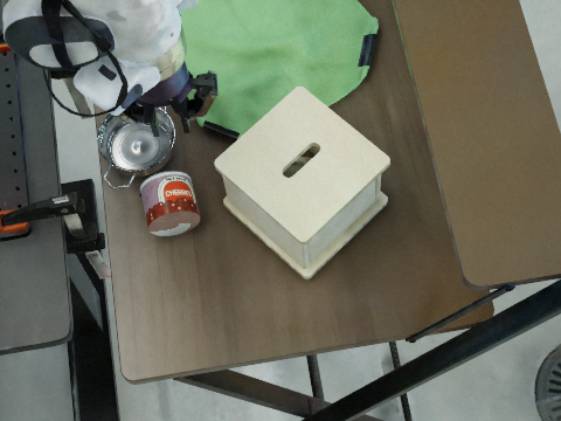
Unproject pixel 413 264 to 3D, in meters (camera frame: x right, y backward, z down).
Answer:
(0.161, -1.320, 0.066)

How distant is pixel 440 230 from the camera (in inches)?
52.62

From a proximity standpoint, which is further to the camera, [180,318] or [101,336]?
[101,336]

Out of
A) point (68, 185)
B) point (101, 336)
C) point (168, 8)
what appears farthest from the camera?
point (68, 185)

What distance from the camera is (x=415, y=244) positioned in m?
1.331

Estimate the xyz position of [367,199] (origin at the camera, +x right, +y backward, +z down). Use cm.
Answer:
(10.5, -131.8, -1.3)

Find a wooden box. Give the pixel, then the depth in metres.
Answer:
[309, 128], 1.281 metres

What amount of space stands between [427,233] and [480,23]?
0.854 ft

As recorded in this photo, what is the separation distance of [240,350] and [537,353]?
87.0 centimetres

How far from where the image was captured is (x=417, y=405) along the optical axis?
1959 millimetres

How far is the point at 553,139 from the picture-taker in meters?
1.240

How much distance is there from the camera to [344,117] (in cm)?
141.0

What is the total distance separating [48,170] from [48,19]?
1.132ft

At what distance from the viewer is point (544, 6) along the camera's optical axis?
228.5cm

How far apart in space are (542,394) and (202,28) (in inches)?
37.08

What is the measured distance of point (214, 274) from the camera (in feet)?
4.358

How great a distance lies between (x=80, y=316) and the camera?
75.44 inches

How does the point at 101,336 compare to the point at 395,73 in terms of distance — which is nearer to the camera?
the point at 395,73
